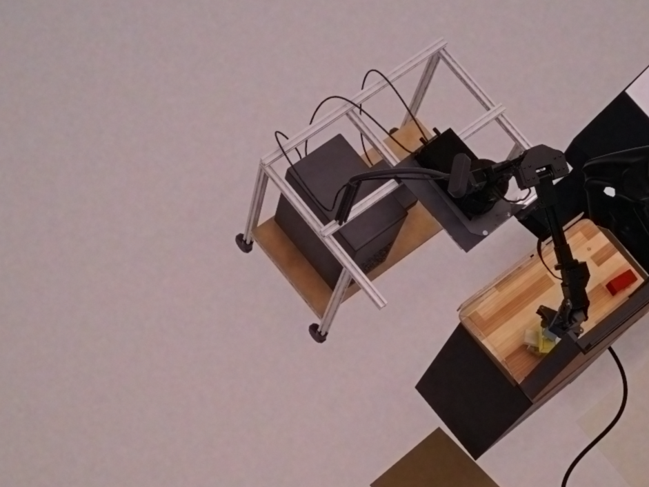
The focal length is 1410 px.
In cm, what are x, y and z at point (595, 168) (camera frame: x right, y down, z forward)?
(63.0, -17.4, 326.1)

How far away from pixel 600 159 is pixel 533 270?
13.93 inches

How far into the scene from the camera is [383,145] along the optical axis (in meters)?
3.18

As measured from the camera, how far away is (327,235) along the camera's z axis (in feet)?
10.07

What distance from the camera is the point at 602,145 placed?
10.863ft

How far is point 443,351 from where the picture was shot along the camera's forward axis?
10.629 feet

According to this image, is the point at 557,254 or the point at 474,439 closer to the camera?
the point at 557,254

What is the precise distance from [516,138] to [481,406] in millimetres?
624

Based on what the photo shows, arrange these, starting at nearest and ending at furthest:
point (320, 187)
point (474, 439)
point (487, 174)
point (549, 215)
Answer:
point (549, 215)
point (487, 174)
point (320, 187)
point (474, 439)

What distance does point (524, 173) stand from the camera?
270.4cm

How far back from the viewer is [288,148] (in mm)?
3120

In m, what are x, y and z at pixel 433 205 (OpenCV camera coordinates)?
(0.239, -0.084, 3.086)

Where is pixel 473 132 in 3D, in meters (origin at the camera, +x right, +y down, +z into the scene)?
(0.340, -0.253, 3.213)

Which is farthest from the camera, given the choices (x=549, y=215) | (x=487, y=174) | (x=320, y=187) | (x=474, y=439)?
(x=474, y=439)

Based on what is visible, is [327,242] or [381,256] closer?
[327,242]

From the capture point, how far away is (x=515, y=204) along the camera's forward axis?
3119 mm

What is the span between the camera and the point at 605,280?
311.9 centimetres

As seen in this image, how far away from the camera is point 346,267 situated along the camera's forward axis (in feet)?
10.07

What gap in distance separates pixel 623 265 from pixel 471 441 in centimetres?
60.7

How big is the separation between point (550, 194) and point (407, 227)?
2.662ft

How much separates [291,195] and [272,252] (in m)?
0.36

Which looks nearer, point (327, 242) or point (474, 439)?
point (327, 242)

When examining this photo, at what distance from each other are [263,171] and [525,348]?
698mm
